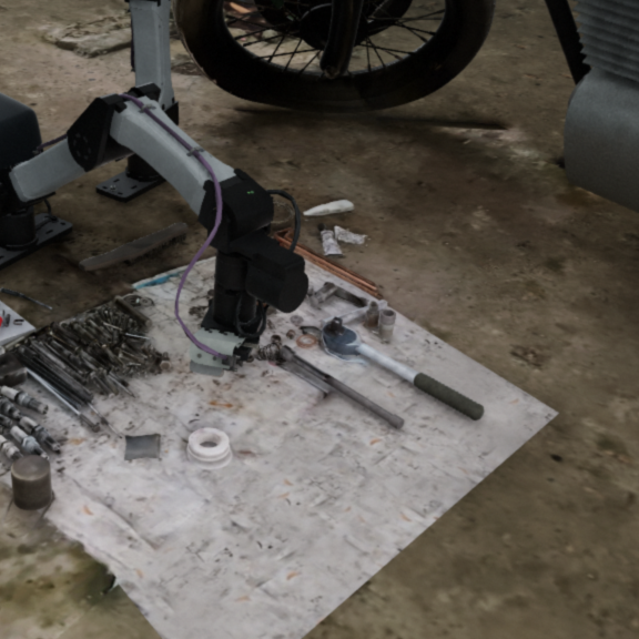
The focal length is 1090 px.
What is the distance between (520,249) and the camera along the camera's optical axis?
1.909 metres

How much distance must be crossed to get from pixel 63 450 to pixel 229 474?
8.21 inches

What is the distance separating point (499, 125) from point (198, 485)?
1328 mm

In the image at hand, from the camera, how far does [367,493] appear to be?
1.346 m

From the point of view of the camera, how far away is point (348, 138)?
2253 mm

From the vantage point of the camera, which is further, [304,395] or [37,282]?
[37,282]

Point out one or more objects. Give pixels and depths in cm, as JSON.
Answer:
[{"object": "motorbike wheel", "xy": [214, 47], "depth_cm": 212.0}, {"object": "ratchet", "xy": [348, 340], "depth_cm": 158.6}]

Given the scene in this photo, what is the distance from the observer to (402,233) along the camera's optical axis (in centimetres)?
191.9

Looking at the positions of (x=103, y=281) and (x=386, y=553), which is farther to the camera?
(x=103, y=281)

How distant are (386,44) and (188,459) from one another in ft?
5.423

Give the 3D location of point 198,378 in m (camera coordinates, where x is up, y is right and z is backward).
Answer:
(-0.082, -0.168, -1.512)

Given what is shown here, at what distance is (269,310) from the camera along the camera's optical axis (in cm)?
165.9

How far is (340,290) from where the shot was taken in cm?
171.2

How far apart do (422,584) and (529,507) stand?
0.198 meters

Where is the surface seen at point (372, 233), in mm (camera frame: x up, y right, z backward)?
(150, 92, -1910)

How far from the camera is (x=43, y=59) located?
2474mm

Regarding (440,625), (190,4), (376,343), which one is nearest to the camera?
(440,625)

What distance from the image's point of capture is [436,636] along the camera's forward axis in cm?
116.3
